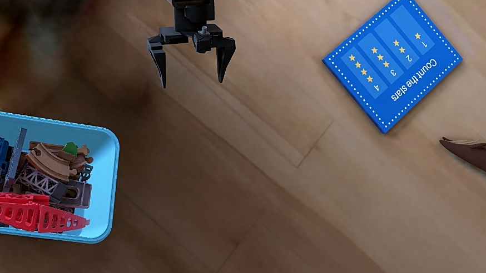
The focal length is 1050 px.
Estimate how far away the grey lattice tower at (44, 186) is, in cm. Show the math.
Physical size ~ 9.6 cm
Edges: (18, 170), (62, 197)
Size in the image = sqrt((62 - 18)**2 + (197 - 170)**2) = 52 px
Distance = focal length * physical size / size in the image = 1050 * 9.6 / 52 = 193.8 cm
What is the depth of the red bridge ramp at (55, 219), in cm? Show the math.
Physical size ~ 4.2 cm
Edges: (52, 232), (59, 209)
Size in the image = sqrt((59 - 52)**2 + (232 - 209)**2) = 24 px
Distance = focal length * physical size / size in the image = 1050 * 4.2 / 24 = 183.8 cm
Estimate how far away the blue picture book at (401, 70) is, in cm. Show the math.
Physical size ~ 22.0 cm
Edges: (362, 25), (423, 96)
Size in the image = sqrt((423 - 362)**2 + (96 - 25)**2) = 94 px
Distance = focal length * physical size / size in the image = 1050 * 22.0 / 94 = 245.7 cm
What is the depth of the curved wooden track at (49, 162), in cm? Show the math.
Physical size ~ 9.1 cm
Edges: (31, 150), (69, 176)
Size in the image = sqrt((69 - 31)**2 + (176 - 150)**2) = 46 px
Distance = focal length * physical size / size in the image = 1050 * 9.1 / 46 = 207.7 cm
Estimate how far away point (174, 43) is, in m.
1.86
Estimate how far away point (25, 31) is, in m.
2.14
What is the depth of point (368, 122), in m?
2.39
